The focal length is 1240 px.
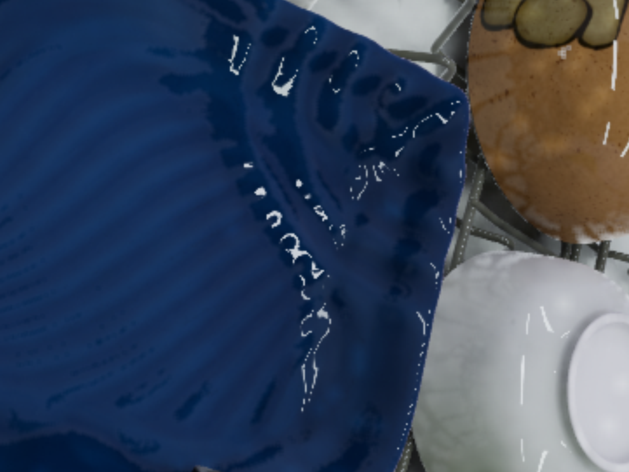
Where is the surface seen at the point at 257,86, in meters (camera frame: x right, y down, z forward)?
(-0.017, -0.043, 0.357)

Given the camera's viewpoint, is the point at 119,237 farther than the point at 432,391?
No

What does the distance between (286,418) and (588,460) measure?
159mm

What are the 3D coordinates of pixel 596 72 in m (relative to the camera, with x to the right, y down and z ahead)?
(0.104, -0.061, 0.473)

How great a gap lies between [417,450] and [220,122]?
192 millimetres

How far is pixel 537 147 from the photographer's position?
48.6 cm

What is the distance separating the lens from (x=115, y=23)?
325mm

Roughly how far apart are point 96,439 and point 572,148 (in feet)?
0.835

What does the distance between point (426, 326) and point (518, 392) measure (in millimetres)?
107

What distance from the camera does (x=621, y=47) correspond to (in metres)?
0.473

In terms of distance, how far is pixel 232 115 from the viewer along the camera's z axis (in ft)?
1.158

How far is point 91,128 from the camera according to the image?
1.041 feet

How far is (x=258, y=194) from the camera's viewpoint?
1.164 feet

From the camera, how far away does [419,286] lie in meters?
0.359

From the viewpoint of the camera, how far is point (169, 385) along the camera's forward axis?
12.31 inches
